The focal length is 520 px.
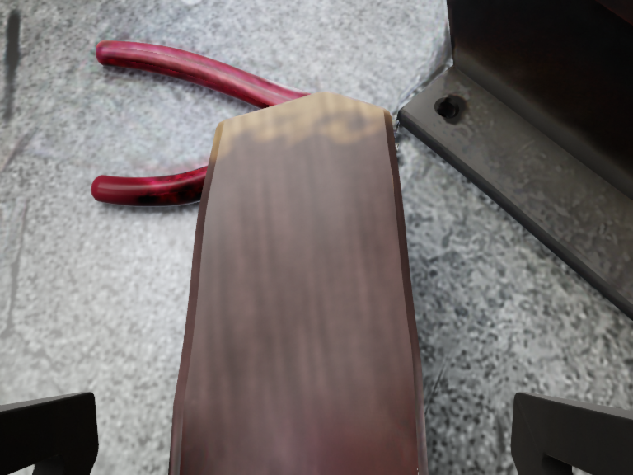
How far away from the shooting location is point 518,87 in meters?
0.236

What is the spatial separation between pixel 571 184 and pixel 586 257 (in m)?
0.035

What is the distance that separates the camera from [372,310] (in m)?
0.146

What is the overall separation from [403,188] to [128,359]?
0.143 meters

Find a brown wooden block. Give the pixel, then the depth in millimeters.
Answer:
(273, 279), 149 millimeters

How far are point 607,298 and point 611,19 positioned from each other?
0.371 feet

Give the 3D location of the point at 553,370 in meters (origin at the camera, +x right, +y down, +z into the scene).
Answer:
(0.098, 0.055, 0.216)

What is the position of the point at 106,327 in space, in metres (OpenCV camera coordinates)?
(-0.089, 0.038, 0.223)

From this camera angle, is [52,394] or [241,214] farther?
[52,394]

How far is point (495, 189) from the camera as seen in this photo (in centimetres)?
23.5

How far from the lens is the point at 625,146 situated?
215 millimetres

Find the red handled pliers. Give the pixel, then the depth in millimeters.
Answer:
(165,55), 259 millimeters

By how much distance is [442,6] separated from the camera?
288 mm

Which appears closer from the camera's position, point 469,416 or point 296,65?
point 469,416

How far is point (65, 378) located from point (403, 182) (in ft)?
0.557

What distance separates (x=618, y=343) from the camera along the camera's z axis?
220 mm

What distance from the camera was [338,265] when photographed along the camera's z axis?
0.494 ft

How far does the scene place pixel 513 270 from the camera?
232 mm

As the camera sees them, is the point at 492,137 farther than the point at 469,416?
Yes
